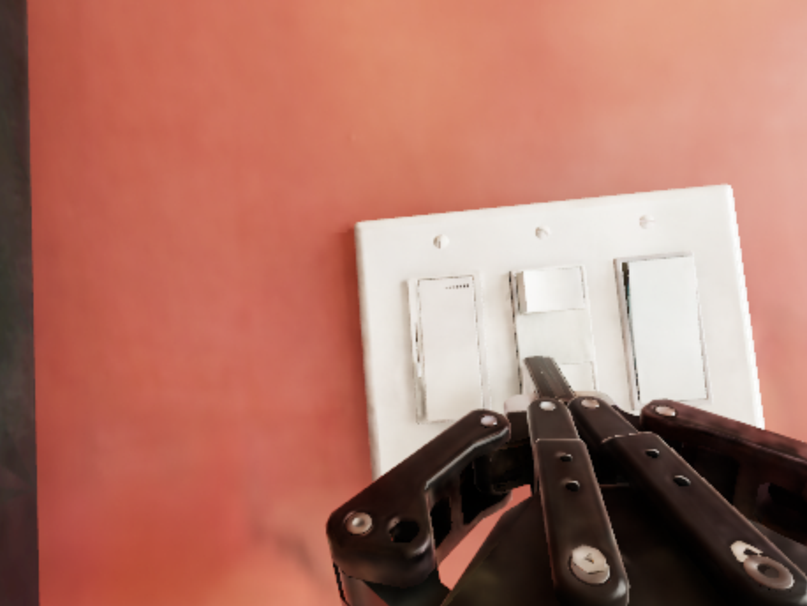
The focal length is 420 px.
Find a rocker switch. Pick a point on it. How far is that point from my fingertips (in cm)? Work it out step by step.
Where the fingertips would meet: at (538, 378), depth: about 16.9 cm
Rocker switch: at (663, 284), depth: about 17.6 cm
Ahead = object depth - fingertip depth = 17.6 - 16.9 = 0.7 cm
Right of the fingertips: about 5.5 cm
Down from the fingertips: about -3.8 cm
Straight-line distance = sqrt(ahead^2 + right^2 + down^2) = sqrt(0.7^2 + 5.5^2 + (-3.8)^2) = 6.7 cm
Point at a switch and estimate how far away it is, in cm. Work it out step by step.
Pixel: (561, 295)
Opposite edges: (518, 293), (583, 287)
Apparent size = sqrt((583 - 518)^2 + (293 - 287)^2) = 65 px
True size: about 2.9 cm
Distance from the camera = focal length * true size / apparent size = 420 * 2.9 / 65 = 18.7 cm
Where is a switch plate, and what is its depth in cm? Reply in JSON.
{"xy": [571, 236], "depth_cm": 18.5}
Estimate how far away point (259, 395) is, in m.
0.196
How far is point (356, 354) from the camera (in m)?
0.195
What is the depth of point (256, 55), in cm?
20.8
